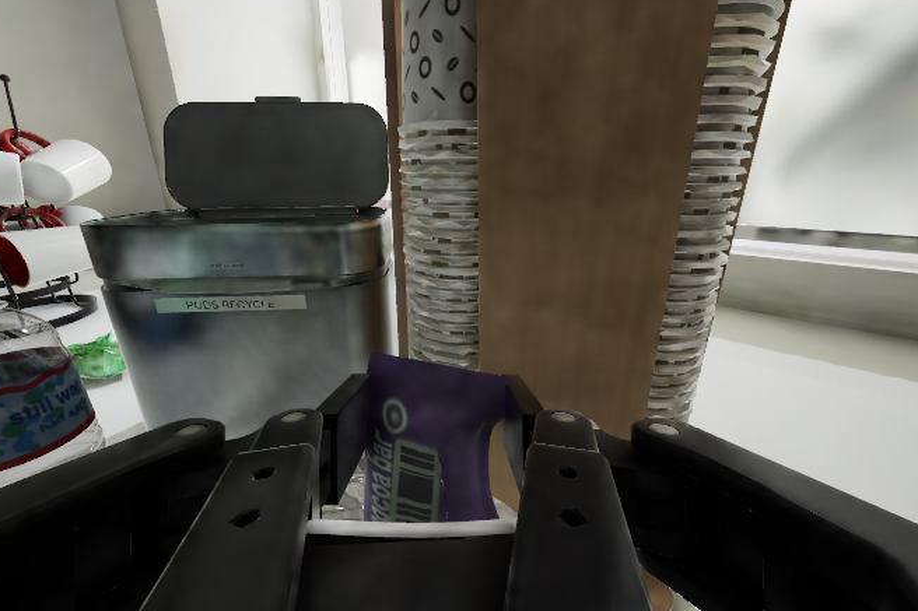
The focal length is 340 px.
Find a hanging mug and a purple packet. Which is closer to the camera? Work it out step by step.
Hanging mug: pixel (59, 179), depth ≈ 56.0 cm
Purple packet: pixel (409, 463), depth ≈ 10.1 cm
Depths: 10.1 < 56.0
Answer: purple packet
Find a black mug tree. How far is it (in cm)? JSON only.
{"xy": [28, 297], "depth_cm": 57.5}
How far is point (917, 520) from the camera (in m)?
0.261
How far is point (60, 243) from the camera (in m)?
0.554
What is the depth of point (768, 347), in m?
0.516
